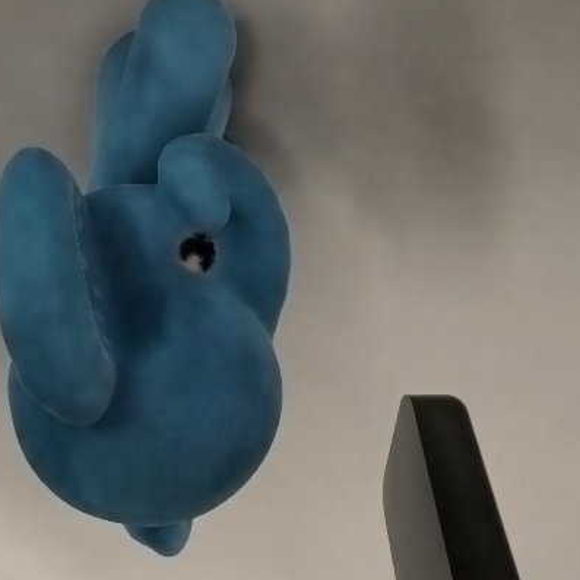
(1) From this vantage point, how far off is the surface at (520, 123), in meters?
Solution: 0.156m
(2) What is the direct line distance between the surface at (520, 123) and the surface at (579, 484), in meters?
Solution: 0.140m
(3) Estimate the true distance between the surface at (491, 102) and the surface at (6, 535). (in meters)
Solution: 0.214m
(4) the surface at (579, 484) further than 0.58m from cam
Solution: no
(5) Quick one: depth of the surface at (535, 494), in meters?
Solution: 0.246m
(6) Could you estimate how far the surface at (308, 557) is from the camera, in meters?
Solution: 0.267m
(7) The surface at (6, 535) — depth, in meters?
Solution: 0.249m
